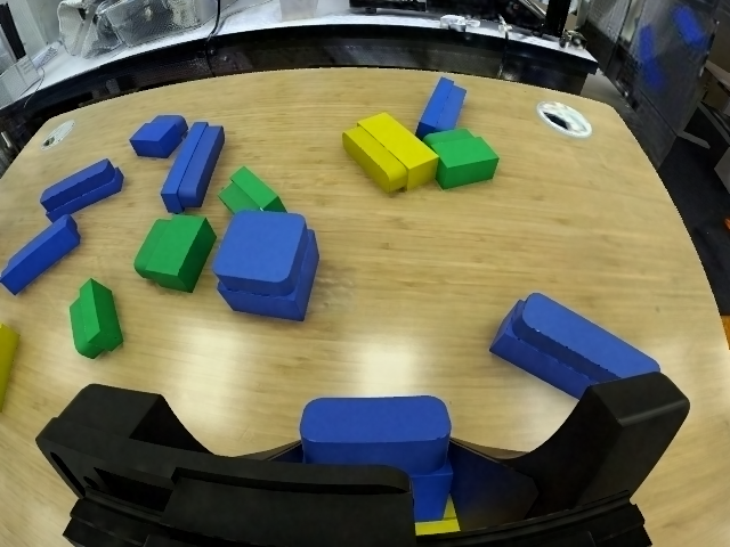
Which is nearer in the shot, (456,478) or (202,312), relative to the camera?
(456,478)

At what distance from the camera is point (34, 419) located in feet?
0.696

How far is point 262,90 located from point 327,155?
207mm

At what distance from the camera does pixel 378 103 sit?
43.4cm

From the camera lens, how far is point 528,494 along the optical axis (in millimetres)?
61

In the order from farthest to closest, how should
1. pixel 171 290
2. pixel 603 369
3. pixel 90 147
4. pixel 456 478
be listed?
pixel 90 147
pixel 171 290
pixel 603 369
pixel 456 478

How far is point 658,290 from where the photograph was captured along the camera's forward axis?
0.279 metres

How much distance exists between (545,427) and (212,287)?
29.9 centimetres

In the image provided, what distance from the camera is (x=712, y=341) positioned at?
243 mm

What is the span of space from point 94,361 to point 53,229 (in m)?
0.185

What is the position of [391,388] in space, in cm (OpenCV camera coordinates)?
(2.0, 8.3, 24.4)

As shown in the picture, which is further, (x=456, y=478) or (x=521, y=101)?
(x=521, y=101)

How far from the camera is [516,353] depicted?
235 millimetres

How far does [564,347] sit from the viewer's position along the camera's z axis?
197 mm

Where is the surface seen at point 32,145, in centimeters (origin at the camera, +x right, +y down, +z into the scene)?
(-72.8, -28.1, 47.6)

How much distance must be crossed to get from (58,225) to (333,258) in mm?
339

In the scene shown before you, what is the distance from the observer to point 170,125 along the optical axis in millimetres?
378
